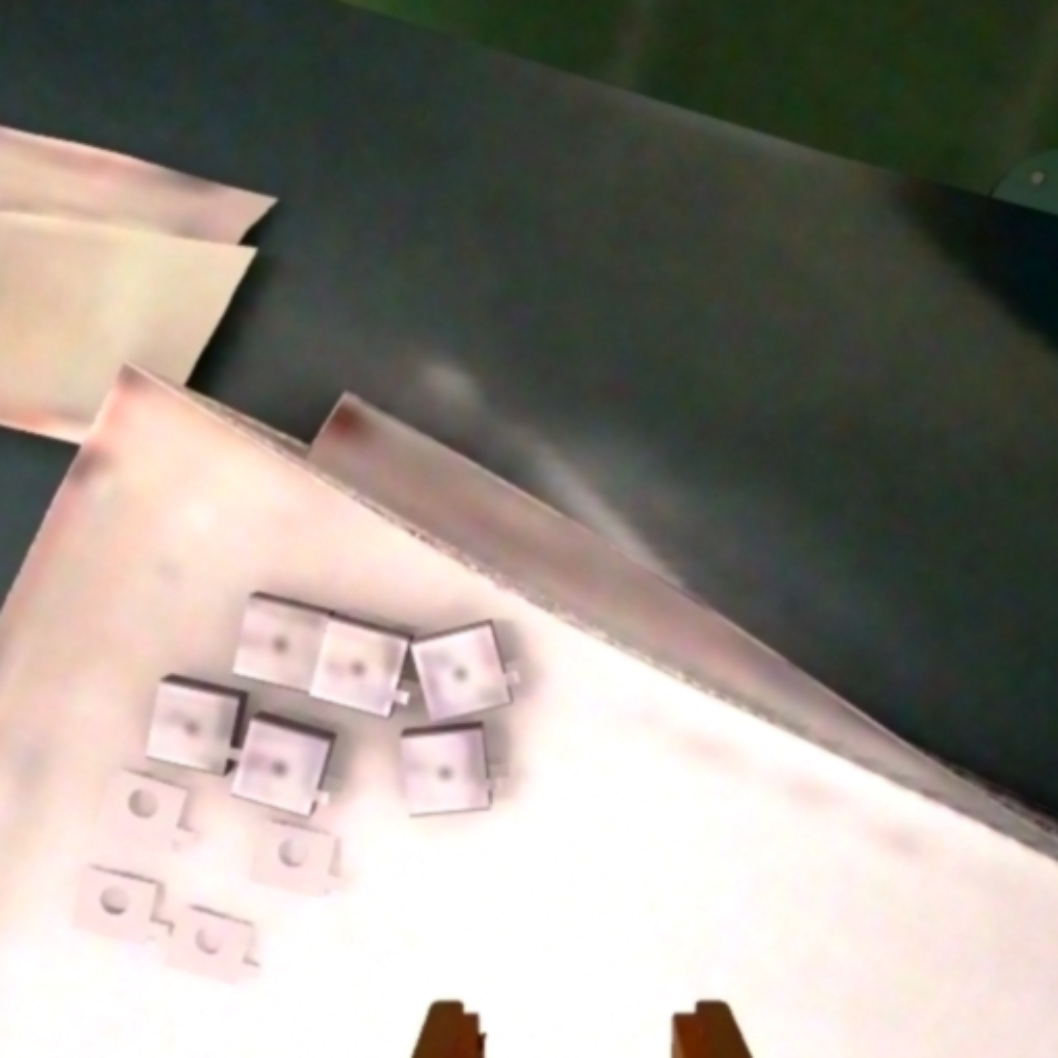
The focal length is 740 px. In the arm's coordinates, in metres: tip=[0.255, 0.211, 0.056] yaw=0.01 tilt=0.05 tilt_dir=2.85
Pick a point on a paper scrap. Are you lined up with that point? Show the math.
Paper scrap: pixel (28, 354)
Where the gripper would land: (585, 838)
Gap right in the picture ≈ -0.154 m
Gap up in the picture ≈ 0.112 m
Picture right, in the arm's axes = (cos(yaw), sin(yaw)) = (cos(0.01), sin(0.01)) = (1.000, 0.010)
Picture up, in the arm's axes = (-sin(yaw), cos(yaw)) = (-0.010, 1.000)
Move = gap right × picture right + gap up × picture up = -0.154 × (1.000, 0.010) + 0.112 × (-0.010, 1.000) = (-0.155, 0.110) m
Goal = tip + move = (0.255, 0.211) + (-0.155, 0.110) = (0.100, 0.321) m
Distance to move = √((-0.155)² + 0.110²) = 0.190 m
Lined up (within 0.02 m)? 0.190 ≥ 0.02, so no
